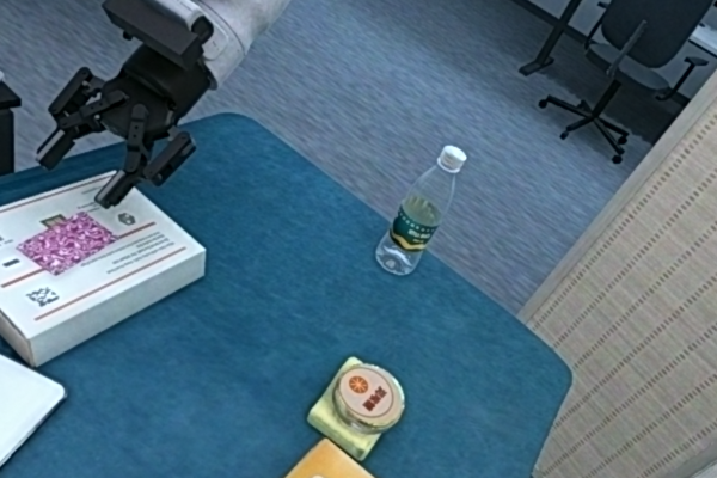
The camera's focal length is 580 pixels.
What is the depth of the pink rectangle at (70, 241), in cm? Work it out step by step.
Real size ~ 8.2 cm
Edges: (34, 261), (102, 225)
Size in pixels = sqrt((102 - 34)**2 + (261 - 225)**2) = 77 px
Distance from the camera = focal length * real size / size in pixels = 580 * 8.2 / 77 = 61.8 cm
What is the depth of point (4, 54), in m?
2.029
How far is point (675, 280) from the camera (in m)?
1.170
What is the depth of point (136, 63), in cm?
55.8
